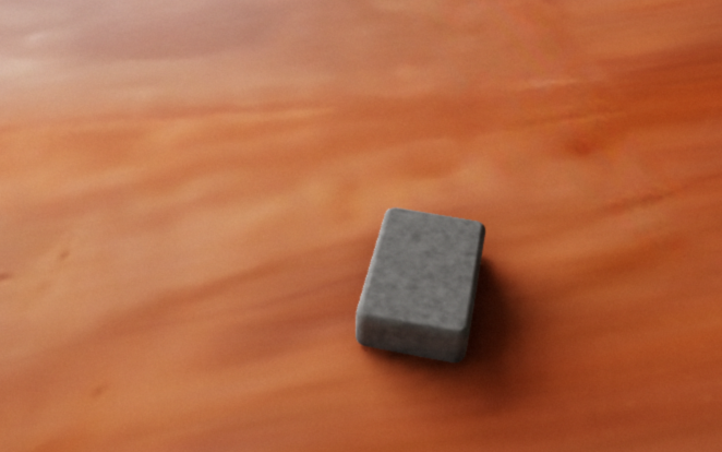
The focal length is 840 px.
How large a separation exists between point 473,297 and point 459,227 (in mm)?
25

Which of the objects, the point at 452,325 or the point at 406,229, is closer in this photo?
the point at 452,325

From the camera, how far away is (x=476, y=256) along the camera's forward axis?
21.8cm

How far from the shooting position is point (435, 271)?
21.4cm

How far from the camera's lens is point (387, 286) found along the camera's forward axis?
21.0cm

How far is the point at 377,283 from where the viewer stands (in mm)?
210

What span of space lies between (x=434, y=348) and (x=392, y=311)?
14 millimetres

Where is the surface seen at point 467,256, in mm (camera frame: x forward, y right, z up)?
(218, 28, -8)

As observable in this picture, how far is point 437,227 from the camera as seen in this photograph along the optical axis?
8.89 inches

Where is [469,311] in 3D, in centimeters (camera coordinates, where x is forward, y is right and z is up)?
(20.5, 2.7, -2.1)

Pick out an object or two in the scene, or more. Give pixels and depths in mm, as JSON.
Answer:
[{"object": "grey sanding sponge", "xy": [429, 248], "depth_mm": 220}]

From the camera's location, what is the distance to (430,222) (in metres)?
0.227

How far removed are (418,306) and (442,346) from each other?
1.1 centimetres

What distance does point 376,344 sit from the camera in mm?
208

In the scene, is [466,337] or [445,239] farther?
[445,239]

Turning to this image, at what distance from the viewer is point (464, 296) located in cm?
20.8
